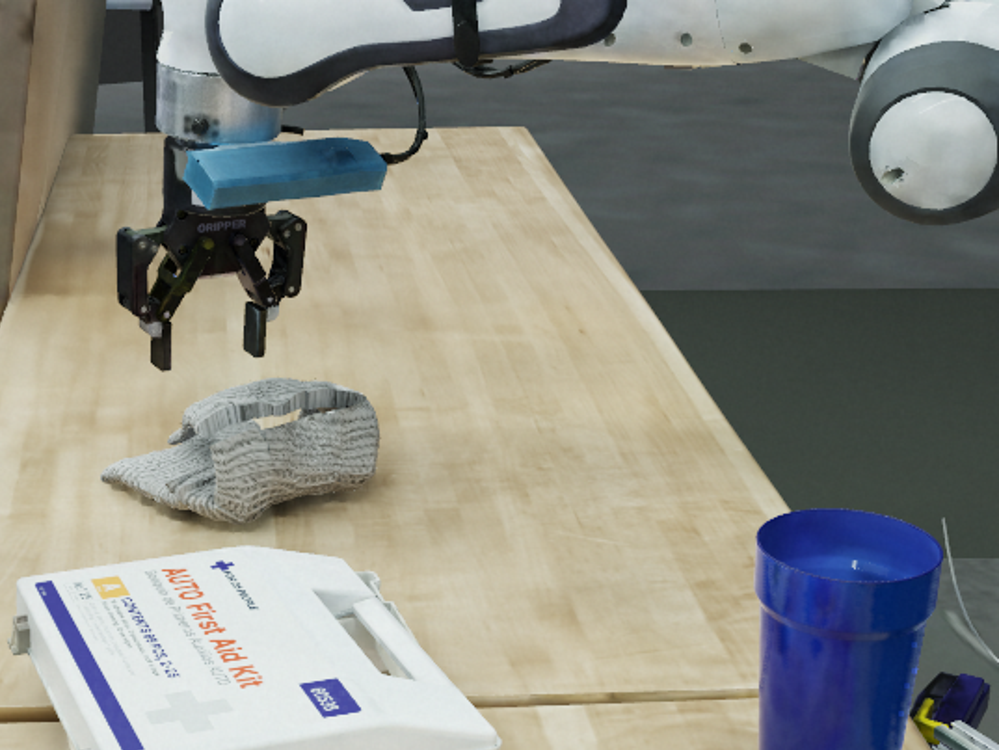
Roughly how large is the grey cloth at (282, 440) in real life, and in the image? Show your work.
True size ≈ 18.1 cm
Edge pixels: (132, 487), (375, 412)
Size in the image = √((375 - 132)² + (487 - 412)²) = 254 px
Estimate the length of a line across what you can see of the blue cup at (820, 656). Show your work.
True size ≈ 7.6 cm
Edge pixels: (759, 656), (920, 656)
Size in the image = 920 - 759 = 161 px
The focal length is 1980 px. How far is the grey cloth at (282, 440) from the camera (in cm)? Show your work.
Depth = focal length · true size / size in the image = 1980 · 18.1 / 254 = 141.1 cm
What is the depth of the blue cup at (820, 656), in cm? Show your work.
Depth = focal length · true size / size in the image = 1980 · 7.6 / 161 = 93.5 cm
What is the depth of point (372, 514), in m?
1.38
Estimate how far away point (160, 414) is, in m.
1.57
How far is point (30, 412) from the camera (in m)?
1.58
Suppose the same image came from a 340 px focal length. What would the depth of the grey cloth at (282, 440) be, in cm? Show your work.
Depth = focal length · true size / size in the image = 340 · 18.1 / 254 = 24.2 cm
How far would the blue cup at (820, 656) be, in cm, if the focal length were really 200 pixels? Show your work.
Depth = focal length · true size / size in the image = 200 · 7.6 / 161 = 9.4 cm
